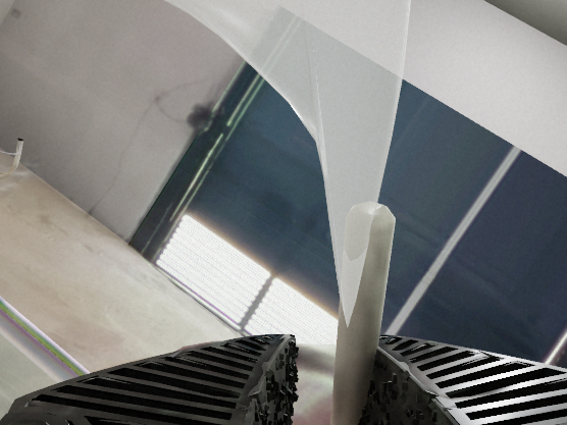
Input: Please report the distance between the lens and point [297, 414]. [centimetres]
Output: 13.2 cm
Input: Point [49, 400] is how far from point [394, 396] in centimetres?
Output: 4.3 cm
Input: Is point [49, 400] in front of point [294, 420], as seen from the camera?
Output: Yes
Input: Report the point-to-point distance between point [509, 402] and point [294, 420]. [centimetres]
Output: 6.3 cm
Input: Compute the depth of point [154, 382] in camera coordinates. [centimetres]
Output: 8.0 cm
